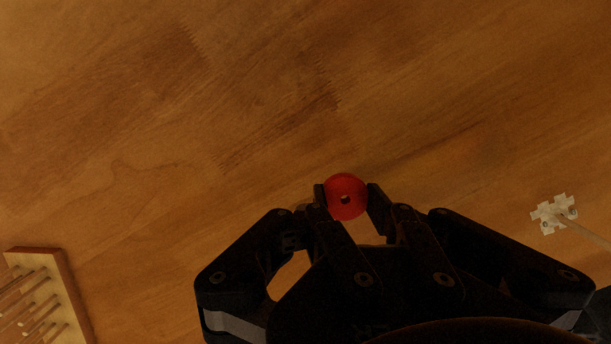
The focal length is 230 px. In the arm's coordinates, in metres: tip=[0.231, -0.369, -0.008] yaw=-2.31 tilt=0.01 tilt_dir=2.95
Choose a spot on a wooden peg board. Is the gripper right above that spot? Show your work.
Wooden peg board: at (44, 285)
Spot straight below the gripper: (333, 168)
Offset right in the picture ≈ -0.325 m
Offset up in the picture ≈ -0.141 m
Picture right, in the arm's axes = (cos(yaw), sin(yaw)) = (cos(-2.31), sin(-2.31)) = (-0.674, -0.739)
Picture up, in the arm's axes = (-sin(yaw), cos(yaw)) = (0.739, -0.674)
Move = offset right × picture right + offset up × picture up = -0.325 × (-0.674, -0.739) + (-0.141) × (0.739, -0.674) = (0.115, 0.335) m
Target = tip + move = (0.231, -0.369) + (0.115, 0.335) = (0.346, -0.034) m
Length of the move = √(0.115² + 0.335²) = 0.354 m
Lined up (within 0.02 m)? 0.354 ≥ 0.02, so no
